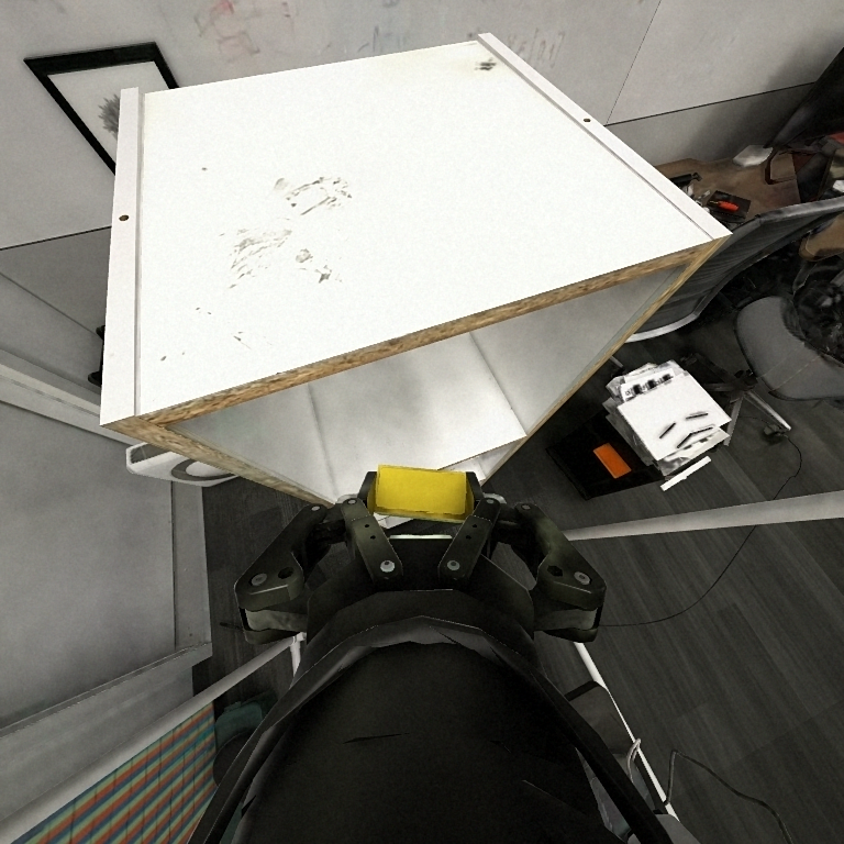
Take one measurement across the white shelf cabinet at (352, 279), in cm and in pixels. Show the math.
True size ≈ 31.5 cm
Opposite edges: (105, 317), (720, 223)
Apparent size = √((720 − 105)² + (317 − 223)²) = 622 px
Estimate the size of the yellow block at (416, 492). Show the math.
True size ≈ 6.0 cm
Opposite edges: (375, 488), (466, 497)
Apparent size = √((466 − 375)² + (497 − 488)²) = 91 px
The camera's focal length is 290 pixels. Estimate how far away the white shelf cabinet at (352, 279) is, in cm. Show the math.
Depth = focal length × true size / apparent size = 290 × 31.5 / 622 = 14.7 cm
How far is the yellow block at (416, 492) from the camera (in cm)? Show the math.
Depth = focal length × true size / apparent size = 290 × 6.0 / 91 = 19.1 cm
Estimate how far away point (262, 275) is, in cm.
14.5
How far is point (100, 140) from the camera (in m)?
0.73
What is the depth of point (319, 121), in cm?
20.6
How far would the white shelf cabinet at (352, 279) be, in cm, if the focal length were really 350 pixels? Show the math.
Depth = focal length × true size / apparent size = 350 × 31.5 / 622 = 17.7 cm
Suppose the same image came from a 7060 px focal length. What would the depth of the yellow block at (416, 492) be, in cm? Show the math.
Depth = focal length × true size / apparent size = 7060 × 6.0 / 91 = 465.5 cm
